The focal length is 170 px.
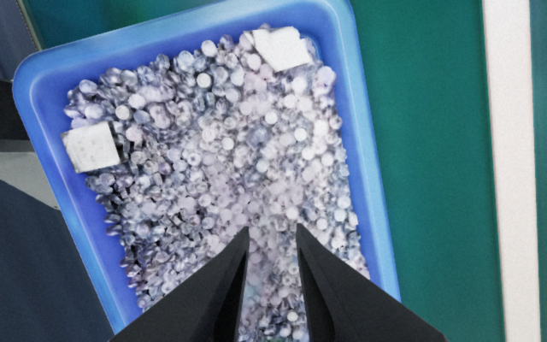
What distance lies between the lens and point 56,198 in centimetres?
13.8

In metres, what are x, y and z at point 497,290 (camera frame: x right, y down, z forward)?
(0.258, 0.138, 0.192)

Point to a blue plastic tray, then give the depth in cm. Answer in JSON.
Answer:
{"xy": [33, 97], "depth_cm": 12.8}

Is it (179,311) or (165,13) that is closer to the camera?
(179,311)

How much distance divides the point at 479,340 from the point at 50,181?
1.569ft

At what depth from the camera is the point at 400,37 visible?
0.154 meters

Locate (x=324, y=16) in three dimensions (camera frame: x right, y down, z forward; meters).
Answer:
(0.039, -0.119, 0.128)

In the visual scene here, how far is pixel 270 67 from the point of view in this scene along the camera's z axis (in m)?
0.134

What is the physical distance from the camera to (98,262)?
147 millimetres

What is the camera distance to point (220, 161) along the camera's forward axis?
162mm

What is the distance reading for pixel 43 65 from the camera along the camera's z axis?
12.4cm

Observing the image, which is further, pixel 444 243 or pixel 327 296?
pixel 444 243

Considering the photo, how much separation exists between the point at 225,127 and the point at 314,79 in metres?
0.088

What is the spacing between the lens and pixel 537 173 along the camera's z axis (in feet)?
0.568

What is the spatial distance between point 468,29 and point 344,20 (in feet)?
0.440

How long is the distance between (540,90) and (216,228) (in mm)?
347

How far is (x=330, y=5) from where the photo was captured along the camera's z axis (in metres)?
0.121

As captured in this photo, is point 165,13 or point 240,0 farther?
point 165,13
